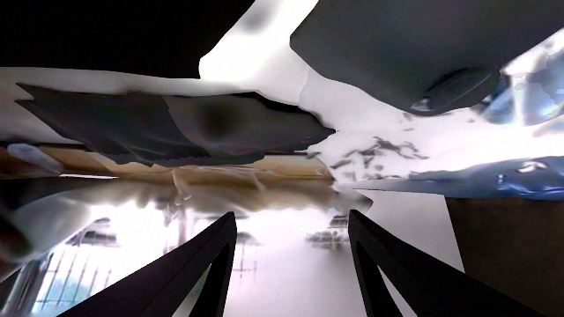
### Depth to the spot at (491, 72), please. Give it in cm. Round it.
About 40cm

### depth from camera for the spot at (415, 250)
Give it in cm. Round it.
About 7cm

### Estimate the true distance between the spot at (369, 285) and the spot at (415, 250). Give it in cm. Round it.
About 3cm

